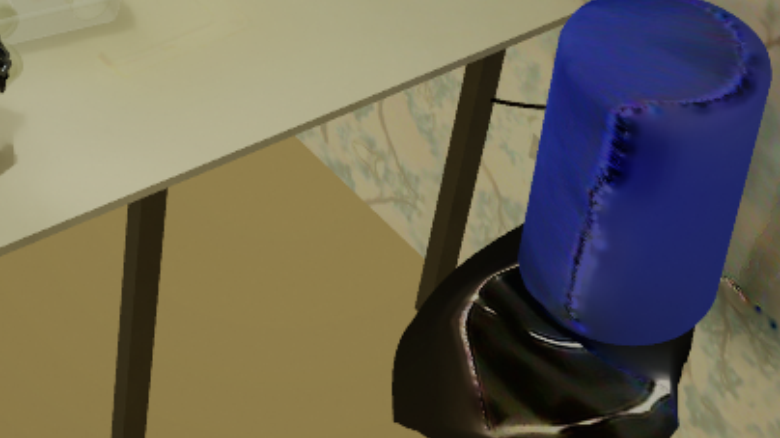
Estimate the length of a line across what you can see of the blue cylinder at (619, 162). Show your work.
Real size ~ 26.7 cm
Endpoints: (538, 142), (742, 193)
Apparent size = sqrt((742 - 538)**2 + (193 - 142)**2) = 210 px
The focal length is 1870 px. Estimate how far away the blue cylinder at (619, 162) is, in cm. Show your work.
Distance from the camera = focal length * real size / apparent size = 1870 * 26.7 / 210 = 237.8 cm
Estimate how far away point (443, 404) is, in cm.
261.1
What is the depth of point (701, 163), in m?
2.301
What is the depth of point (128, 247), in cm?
270.8
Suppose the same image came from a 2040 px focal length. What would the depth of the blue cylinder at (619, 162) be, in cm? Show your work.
Distance from the camera = focal length * real size / apparent size = 2040 * 26.7 / 210 = 259.4 cm
